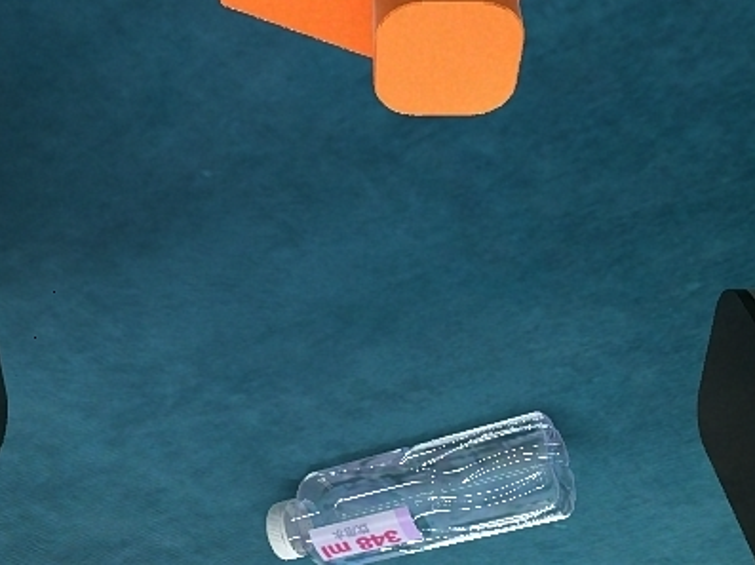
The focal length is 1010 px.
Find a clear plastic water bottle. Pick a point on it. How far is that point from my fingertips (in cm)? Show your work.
Where the fingertips would meet: at (352, 324), depth ≈ 12.6 cm
Clear plastic water bottle: at (362, 499), depth ≈ 56.4 cm
Ahead = object depth - fingertip depth = 56.4 - 12.6 = 43.8 cm
Right of the fingertips ≈ 0.7 cm
Down from the fingertips ≈ 14.2 cm
Total distance = sqrt(ahead^2 + right^2 + down^2) = sqrt(43.8^2 + 0.7^2 + 14.2^2) = 46.0 cm
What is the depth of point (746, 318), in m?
0.109
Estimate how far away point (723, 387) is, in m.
0.116
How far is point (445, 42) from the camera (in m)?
0.187
